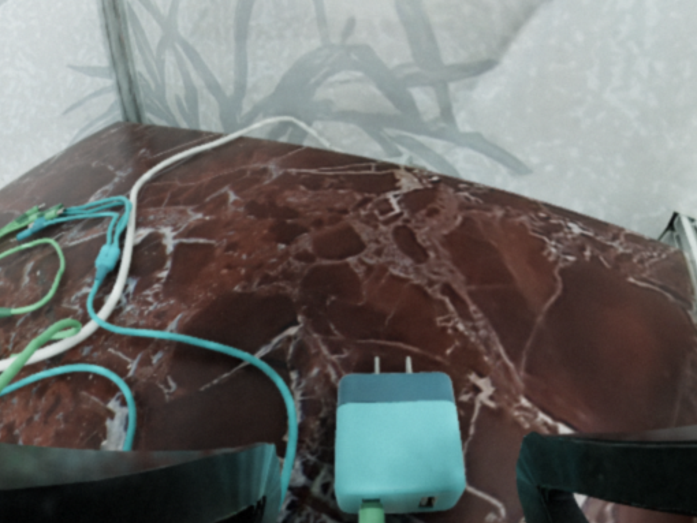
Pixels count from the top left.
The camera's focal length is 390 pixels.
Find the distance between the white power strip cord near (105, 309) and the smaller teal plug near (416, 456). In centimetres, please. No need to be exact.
18 cm.
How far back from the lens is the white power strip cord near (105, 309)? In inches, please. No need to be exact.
7 in.
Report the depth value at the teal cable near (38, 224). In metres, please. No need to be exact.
0.26 m.
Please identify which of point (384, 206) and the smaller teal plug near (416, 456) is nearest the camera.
The smaller teal plug near (416, 456).
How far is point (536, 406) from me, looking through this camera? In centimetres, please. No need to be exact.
15 cm.
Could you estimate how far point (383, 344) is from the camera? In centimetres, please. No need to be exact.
18 cm.
